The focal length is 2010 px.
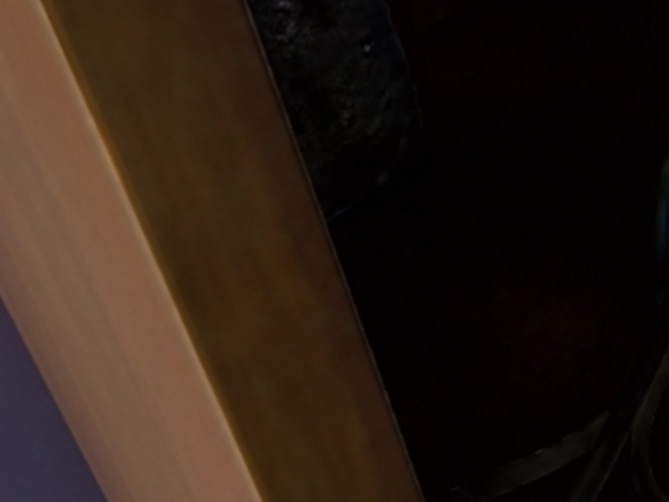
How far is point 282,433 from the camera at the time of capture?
0.199m

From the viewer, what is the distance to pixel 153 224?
0.587 feet

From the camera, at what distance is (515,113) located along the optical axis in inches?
24.35

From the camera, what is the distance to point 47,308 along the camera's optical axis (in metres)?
0.409

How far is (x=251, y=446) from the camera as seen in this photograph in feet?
0.649

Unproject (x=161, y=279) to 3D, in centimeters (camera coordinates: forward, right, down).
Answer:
(18.5, -1.6, 0.3)

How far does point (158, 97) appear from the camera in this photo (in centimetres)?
17.2

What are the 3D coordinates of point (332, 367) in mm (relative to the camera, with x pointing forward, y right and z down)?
(197, 0, 11)

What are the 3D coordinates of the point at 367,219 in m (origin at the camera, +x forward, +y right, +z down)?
(0.600, 0.010, -0.009)

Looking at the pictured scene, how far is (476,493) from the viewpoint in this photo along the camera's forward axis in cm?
45.6

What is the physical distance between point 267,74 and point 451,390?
0.367 meters

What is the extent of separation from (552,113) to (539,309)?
0.086 metres

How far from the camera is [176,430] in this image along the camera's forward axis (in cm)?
26.0

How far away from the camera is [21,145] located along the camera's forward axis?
0.258 metres
